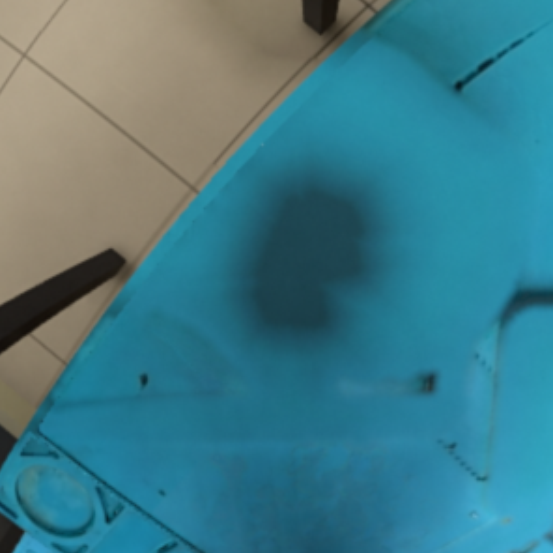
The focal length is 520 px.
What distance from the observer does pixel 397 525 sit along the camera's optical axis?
0.160 meters

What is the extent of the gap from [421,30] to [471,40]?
14mm

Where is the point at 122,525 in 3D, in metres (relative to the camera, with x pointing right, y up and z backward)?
(-0.058, -0.088, -0.169)

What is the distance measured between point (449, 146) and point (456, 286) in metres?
0.039

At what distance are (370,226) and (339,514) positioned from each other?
0.095 meters

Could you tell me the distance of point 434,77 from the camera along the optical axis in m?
0.129

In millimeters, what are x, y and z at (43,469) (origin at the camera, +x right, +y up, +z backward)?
(-85, -65, -166)

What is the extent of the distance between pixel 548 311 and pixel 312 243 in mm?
72

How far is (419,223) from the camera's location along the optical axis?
0.138 meters

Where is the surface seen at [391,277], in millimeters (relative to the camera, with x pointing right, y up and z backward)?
(31, 0, -142)

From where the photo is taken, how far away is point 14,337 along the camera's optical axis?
0.629 metres

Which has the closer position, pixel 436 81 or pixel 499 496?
pixel 436 81

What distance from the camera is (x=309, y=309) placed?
14.6 centimetres

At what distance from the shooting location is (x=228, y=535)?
0.165 meters

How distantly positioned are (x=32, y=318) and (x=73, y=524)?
21.81 inches

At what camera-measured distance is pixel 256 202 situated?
140 millimetres

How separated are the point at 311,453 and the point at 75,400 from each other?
0.078 meters

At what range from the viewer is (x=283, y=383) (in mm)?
151

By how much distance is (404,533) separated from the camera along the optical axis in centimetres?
16.0
